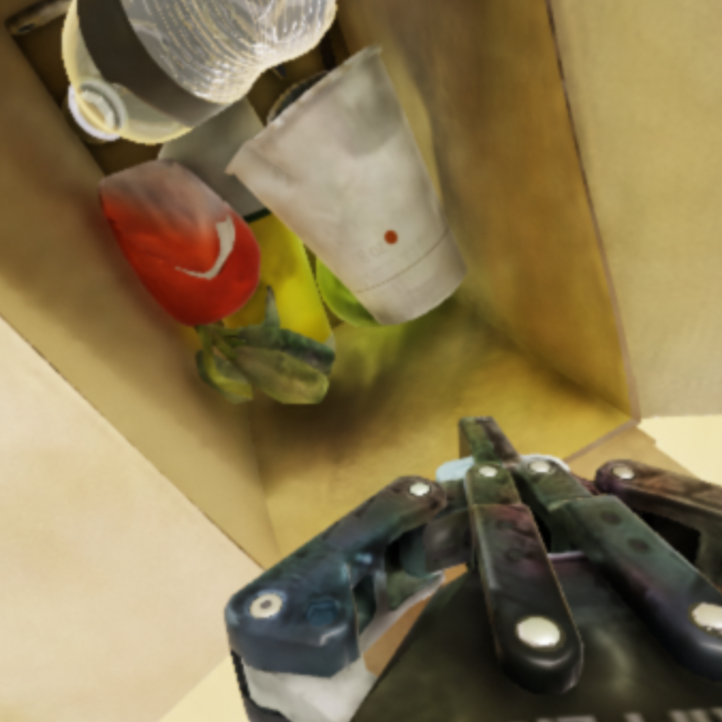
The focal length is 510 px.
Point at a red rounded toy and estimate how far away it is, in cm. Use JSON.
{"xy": [180, 274], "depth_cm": 23.2}
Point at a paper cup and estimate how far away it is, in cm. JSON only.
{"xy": [394, 255], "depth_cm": 24.5}
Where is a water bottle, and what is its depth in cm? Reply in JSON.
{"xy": [174, 48], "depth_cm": 19.3}
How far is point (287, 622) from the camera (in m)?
0.084
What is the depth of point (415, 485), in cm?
12.2
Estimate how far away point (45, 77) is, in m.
0.274
